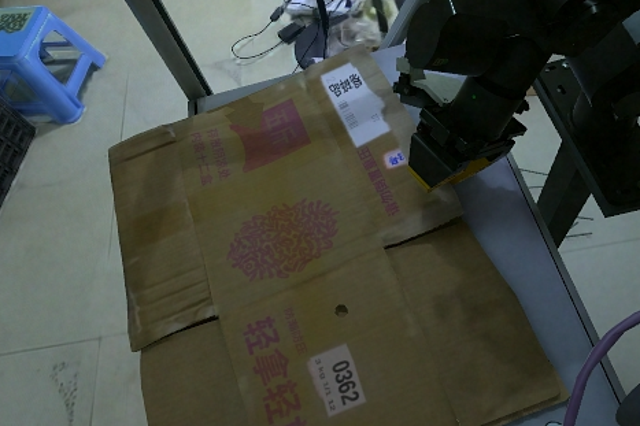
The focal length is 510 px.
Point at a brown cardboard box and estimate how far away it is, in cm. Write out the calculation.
Location: (232, 252)
Opposite edges: (130, 347), (467, 224)
Apparent size = √((467 − 130)² + (347 − 224)²) = 359 px
Physical size ≈ 40.0 cm
Distance = focal length × physical size ÷ apparent size = 510 × 40.0 ÷ 359 = 56.8 cm
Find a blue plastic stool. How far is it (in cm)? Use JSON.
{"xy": [6, 32], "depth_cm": 173.9}
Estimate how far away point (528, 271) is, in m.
0.535
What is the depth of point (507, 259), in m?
0.546
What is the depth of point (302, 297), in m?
0.554
